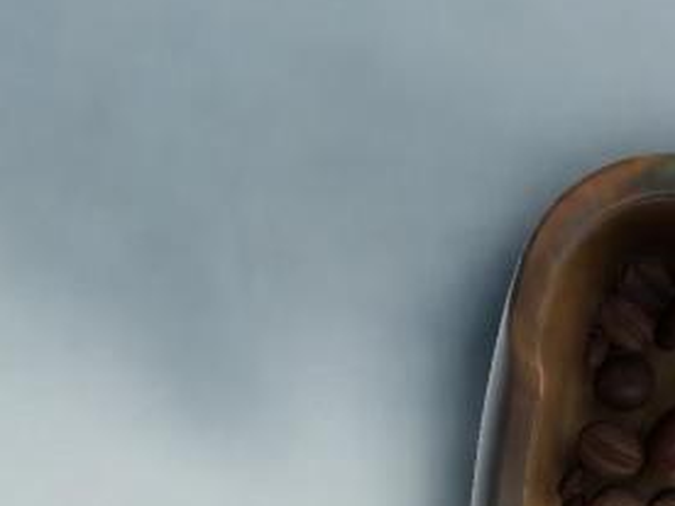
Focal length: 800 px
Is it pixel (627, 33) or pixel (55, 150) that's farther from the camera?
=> pixel (55, 150)
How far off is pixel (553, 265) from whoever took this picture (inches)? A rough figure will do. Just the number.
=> 4
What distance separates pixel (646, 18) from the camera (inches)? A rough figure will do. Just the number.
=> 4
